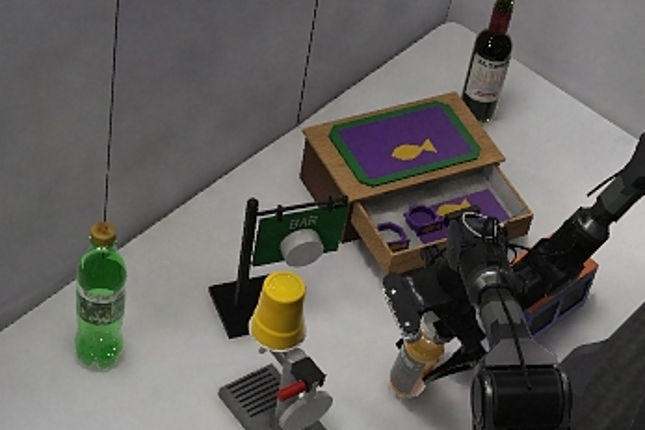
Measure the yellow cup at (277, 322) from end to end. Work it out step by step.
True span ≈ 10.2 cm
Endpoints: (277, 271), (277, 351)
Span in the image = 351 − 271 = 80 px
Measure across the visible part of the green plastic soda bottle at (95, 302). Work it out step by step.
True span ≈ 6.1 cm
Endpoints: (76, 302), (125, 303)
Span in the image = √((125 − 76)² + (303 − 302)²) = 49 px
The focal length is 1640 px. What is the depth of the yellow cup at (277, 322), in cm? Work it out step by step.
Distance from the camera = focal length × true span / span in the image = 1640 × 10.2 / 80 = 209.1 cm
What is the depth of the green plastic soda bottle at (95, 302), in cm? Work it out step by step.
Distance from the camera = focal length × true span / span in the image = 1640 × 6.1 / 49 = 204.2 cm
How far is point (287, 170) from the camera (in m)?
2.49
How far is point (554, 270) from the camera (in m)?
2.20
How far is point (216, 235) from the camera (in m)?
2.38
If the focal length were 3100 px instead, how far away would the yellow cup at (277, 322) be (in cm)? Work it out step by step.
Distance from the camera = focal length × true span / span in the image = 3100 × 10.2 / 80 = 395.2 cm
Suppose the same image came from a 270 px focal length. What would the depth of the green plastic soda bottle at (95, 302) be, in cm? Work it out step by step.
Distance from the camera = focal length × true span / span in the image = 270 × 6.1 / 49 = 33.6 cm
